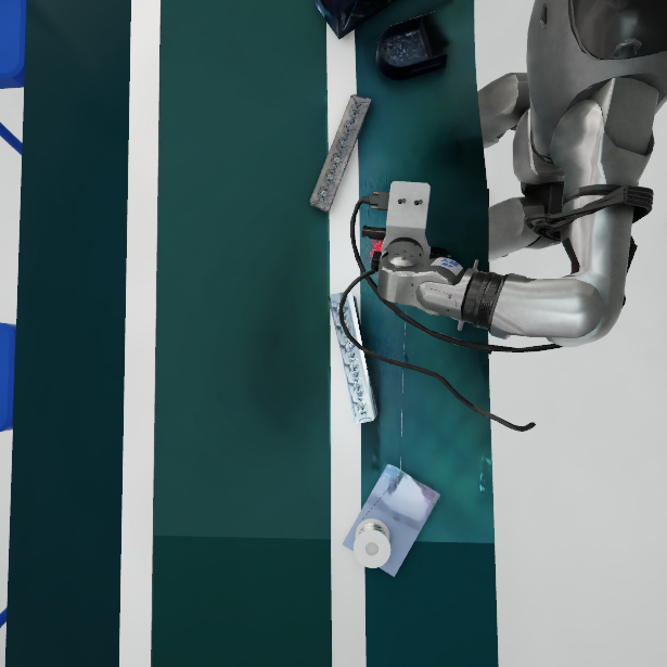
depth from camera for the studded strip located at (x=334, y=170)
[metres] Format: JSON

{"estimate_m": 0.801}

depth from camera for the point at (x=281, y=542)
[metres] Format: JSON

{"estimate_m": 0.784}

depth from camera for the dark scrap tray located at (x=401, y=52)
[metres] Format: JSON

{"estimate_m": 0.814}

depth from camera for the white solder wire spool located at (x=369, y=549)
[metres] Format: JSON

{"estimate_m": 0.716}

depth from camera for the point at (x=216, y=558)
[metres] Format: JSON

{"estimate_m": 0.792}

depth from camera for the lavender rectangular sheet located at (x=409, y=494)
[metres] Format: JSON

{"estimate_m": 0.767}

